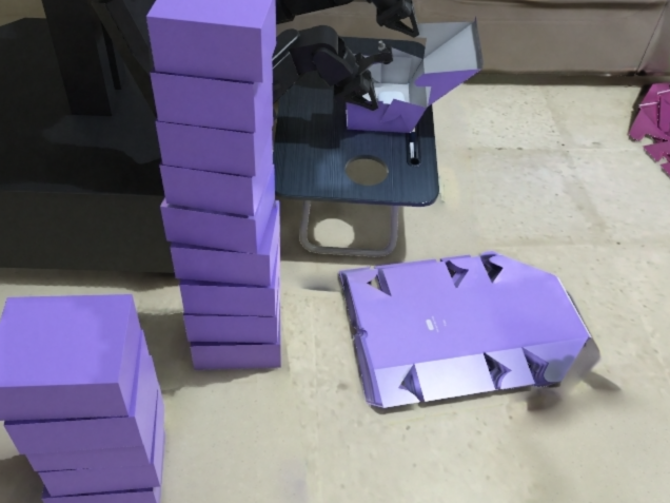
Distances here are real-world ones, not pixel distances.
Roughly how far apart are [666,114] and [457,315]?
95.3cm

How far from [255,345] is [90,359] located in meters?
0.43

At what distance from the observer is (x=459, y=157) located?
178.1 cm

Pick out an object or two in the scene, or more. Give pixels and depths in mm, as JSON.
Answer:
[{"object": "purple carton", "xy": [133, 480], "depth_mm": 1053}, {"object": "dark lap desk", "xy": [320, 149], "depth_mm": 1474}]

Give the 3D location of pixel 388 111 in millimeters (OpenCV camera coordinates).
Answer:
(109, -288, 1463)

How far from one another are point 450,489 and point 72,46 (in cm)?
104.0

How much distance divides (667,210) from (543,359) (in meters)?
0.60

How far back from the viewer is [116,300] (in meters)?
0.93

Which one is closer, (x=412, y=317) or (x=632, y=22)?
(x=412, y=317)

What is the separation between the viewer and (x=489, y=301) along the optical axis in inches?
56.03

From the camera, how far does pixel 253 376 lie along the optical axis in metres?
1.31

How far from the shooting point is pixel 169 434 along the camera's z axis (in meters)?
1.22

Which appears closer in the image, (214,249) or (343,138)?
(214,249)

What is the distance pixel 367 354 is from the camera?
132.5 cm

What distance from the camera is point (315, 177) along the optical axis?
1.42m

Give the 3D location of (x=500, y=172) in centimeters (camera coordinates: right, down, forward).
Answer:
(40.8, -19.4, 174.9)

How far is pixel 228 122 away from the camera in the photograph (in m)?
0.94

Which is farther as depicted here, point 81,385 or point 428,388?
point 428,388
